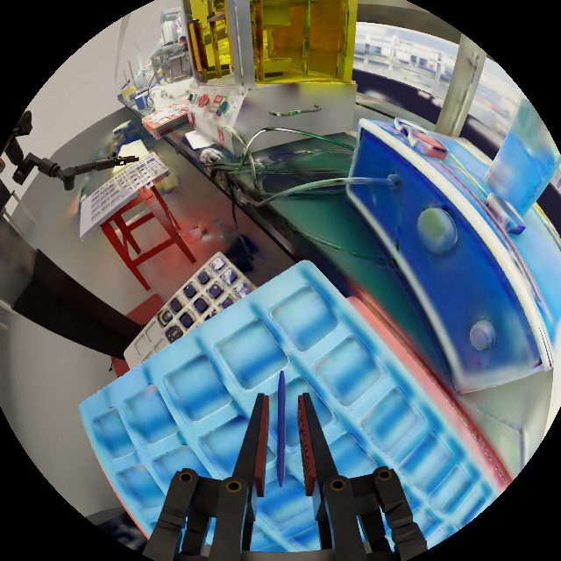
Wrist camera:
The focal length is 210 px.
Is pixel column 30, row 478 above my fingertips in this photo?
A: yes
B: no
B: no
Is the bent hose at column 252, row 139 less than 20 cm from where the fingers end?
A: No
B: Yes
A: No
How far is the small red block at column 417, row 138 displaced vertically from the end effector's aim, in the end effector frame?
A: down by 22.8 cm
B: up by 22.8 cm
B: up by 22.8 cm
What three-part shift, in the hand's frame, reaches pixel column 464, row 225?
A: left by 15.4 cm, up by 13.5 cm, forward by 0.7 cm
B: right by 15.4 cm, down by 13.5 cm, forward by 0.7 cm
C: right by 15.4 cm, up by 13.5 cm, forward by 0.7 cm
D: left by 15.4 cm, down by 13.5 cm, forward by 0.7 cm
C: right by 15.4 cm, up by 13.5 cm, forward by 0.7 cm
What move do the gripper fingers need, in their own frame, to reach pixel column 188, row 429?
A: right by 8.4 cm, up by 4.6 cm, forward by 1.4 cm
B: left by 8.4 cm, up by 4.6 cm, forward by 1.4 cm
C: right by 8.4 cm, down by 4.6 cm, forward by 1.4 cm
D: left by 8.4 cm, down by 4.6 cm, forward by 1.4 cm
D: left by 8.4 cm, down by 4.6 cm, forward by 1.4 cm
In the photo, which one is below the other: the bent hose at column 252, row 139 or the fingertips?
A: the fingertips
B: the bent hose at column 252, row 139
A: the fingertips
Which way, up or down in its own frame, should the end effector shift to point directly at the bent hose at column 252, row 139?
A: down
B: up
B: up
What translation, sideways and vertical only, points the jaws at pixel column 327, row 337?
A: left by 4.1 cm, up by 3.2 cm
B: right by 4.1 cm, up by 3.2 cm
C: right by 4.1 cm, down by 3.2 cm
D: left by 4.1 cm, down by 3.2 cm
B: right by 4.1 cm, up by 3.2 cm
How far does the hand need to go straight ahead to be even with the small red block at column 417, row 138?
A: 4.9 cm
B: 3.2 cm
B: 3.2 cm
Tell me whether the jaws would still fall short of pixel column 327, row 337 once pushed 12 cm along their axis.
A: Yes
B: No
B: No
